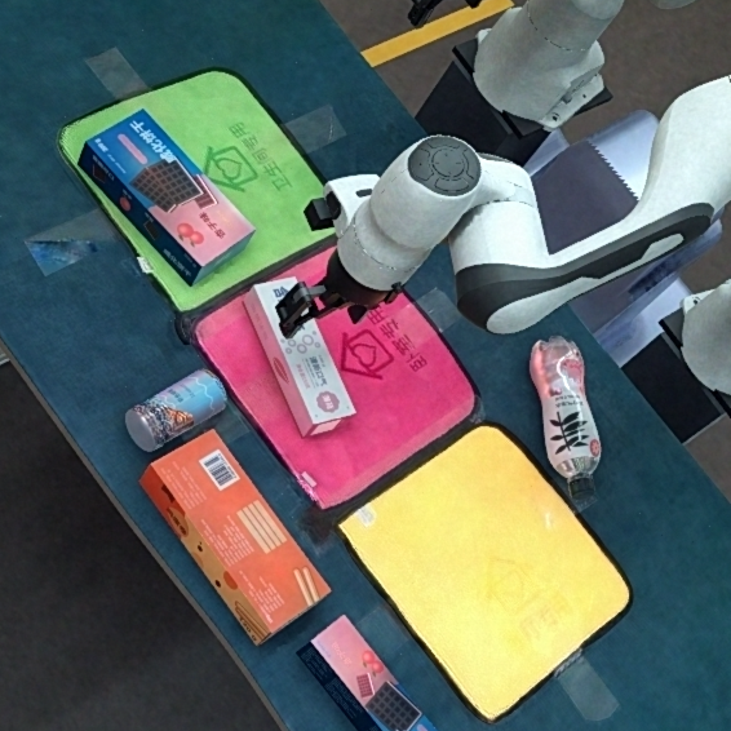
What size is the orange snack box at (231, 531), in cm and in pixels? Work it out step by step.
Real size ~ 22.6 cm
Edge pixels: (173, 450), (294, 619)
Size in the image = sqrt((294 - 173)**2 + (619 - 450)**2) = 208 px
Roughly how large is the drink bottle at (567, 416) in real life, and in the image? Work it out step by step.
Real size ~ 18.9 cm
Edge pixels: (550, 337), (580, 477)
Size in the image = sqrt((580 - 550)**2 + (477 - 337)**2) = 143 px
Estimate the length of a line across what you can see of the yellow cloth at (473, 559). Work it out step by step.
Real size ~ 30.6 cm
Edge pixels: (423, 457), (537, 690)
Size in the image = sqrt((537 - 423)**2 + (690 - 457)**2) = 259 px
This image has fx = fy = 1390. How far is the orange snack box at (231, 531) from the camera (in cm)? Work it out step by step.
Distance = focal length * real size / size in the image = 1390 * 22.6 / 208 = 151.0 cm
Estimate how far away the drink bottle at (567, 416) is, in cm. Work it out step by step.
Distance = focal length * real size / size in the image = 1390 * 18.9 / 143 = 183.7 cm
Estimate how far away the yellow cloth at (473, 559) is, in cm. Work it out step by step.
Distance = focal length * real size / size in the image = 1390 * 30.6 / 259 = 164.2 cm
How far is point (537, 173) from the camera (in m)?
2.131
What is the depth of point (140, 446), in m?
1.562
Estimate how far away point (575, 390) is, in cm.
175.5
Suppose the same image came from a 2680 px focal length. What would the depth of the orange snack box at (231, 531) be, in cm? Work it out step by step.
Distance = focal length * real size / size in the image = 2680 * 22.6 / 208 = 291.2 cm
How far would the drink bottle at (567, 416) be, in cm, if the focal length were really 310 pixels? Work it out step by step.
Distance = focal length * real size / size in the image = 310 * 18.9 / 143 = 41.0 cm
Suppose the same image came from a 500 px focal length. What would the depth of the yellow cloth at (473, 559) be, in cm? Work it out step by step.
Distance = focal length * real size / size in the image = 500 * 30.6 / 259 = 59.1 cm
